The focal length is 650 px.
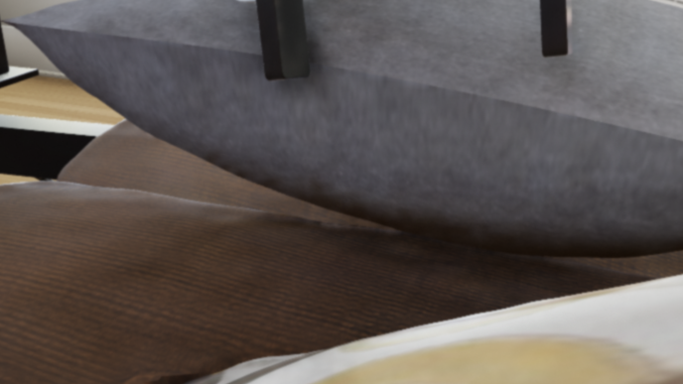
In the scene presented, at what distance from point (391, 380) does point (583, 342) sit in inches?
1.29

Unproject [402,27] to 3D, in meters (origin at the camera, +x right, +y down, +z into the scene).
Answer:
(0.022, -0.060, 0.233)

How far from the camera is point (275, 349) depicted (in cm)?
25.3

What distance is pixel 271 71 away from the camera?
0.218 m

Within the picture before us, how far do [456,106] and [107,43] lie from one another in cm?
14.6

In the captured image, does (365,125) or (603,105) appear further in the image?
(365,125)

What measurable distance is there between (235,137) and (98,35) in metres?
0.067

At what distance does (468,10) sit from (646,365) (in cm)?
17.8

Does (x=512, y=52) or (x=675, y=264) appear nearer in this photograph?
(x=512, y=52)

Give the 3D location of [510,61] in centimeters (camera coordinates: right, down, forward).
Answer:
(5.8, -4.5, 21.6)

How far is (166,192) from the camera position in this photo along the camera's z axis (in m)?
0.445

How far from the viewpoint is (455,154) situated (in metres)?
0.232

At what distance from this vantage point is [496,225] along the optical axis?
245 millimetres

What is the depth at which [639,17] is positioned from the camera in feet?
0.717

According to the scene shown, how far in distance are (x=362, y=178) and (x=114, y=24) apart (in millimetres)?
118

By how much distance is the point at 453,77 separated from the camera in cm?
22.0

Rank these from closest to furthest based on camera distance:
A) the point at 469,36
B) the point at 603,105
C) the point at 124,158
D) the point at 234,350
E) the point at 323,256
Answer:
the point at 603,105 → the point at 469,36 → the point at 234,350 → the point at 323,256 → the point at 124,158

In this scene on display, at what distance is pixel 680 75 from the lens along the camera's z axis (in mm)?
197

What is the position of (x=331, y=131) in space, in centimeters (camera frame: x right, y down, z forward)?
(-0.4, -2.4, 25.3)

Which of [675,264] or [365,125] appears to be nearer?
[365,125]

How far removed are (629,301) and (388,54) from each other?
14.2 centimetres

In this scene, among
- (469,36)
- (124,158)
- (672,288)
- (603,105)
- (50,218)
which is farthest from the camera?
(124,158)

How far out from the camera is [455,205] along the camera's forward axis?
0.248m
